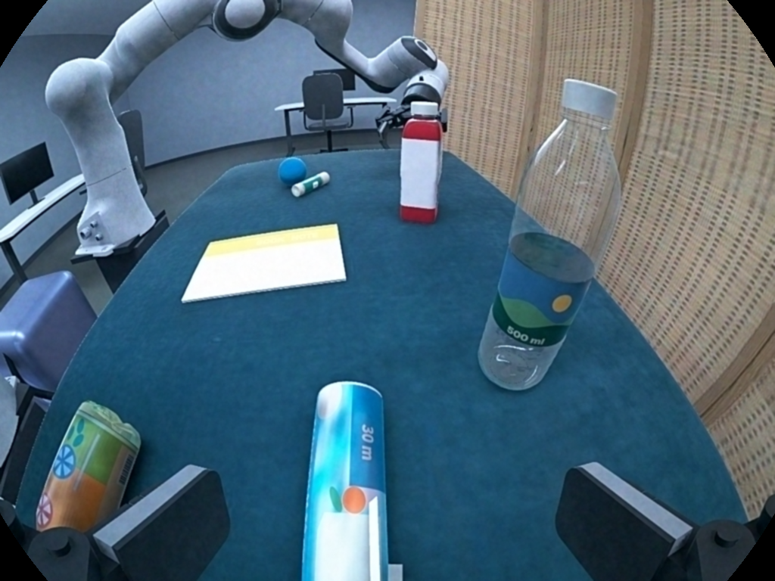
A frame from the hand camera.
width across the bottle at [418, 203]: 6.1 cm
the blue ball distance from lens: 60.1 cm
